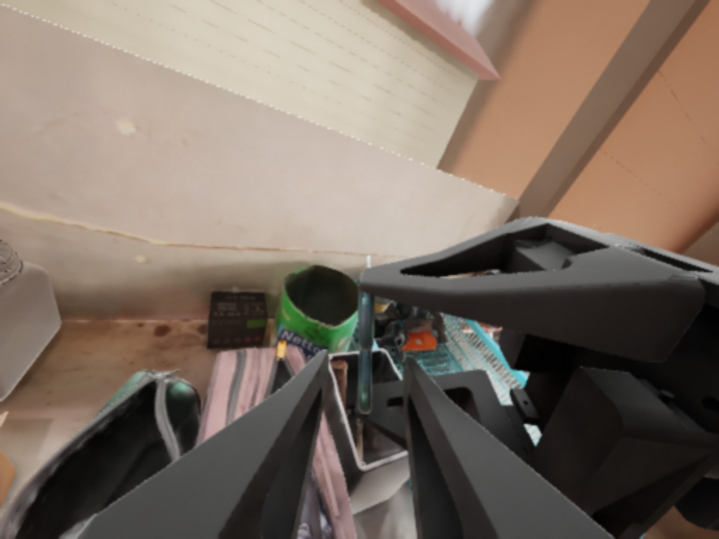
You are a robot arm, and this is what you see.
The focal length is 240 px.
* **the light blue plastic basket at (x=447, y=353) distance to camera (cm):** 64.0
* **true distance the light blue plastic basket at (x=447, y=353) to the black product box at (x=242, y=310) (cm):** 50.7
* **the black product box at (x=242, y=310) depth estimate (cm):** 44.3
